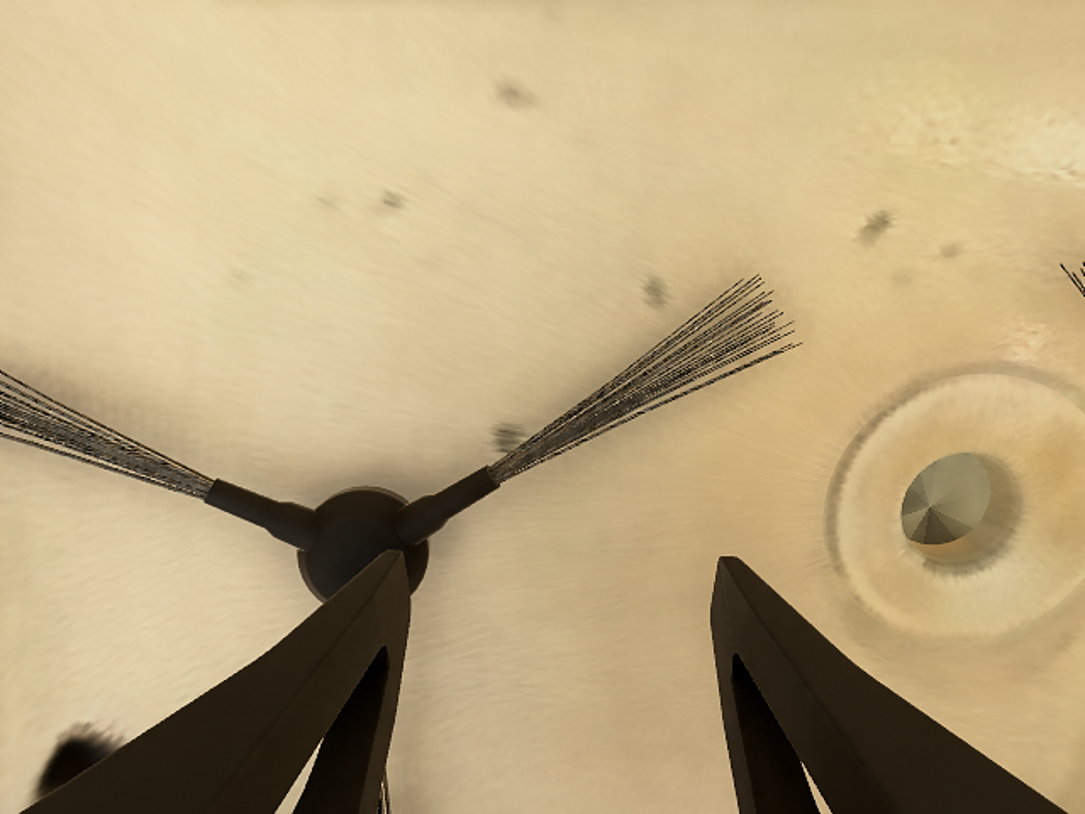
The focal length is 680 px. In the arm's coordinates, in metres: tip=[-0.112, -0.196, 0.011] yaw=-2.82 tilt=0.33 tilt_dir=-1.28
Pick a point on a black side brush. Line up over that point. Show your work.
Black side brush: at (394, 526)
Where the gripper would land: (559, 507)
Error right in the picture ≈ -0.032 m
Error up in the picture ≈ 0.002 m
Picture right, in the arm's axes = (cos(yaw), sin(yaw)) = (cos(-2.82), sin(-2.82)) = (-0.949, -0.316)
Picture up, in the arm's axes = (-sin(yaw), cos(yaw)) = (0.316, -0.949)
Move = error right × picture right + error up × picture up = -0.032 × (-0.949, -0.316) + 0.002 × (0.316, -0.949) = (0.031, 0.008) m
New position = tip + move = (-0.112, -0.196) + (0.031, 0.008) = (-0.081, -0.188) m
Length of the move = √(0.031² + 0.008²) = 0.032 m
Already lined up (within 0.02 m)? 0.032 ≥ 0.02, so no
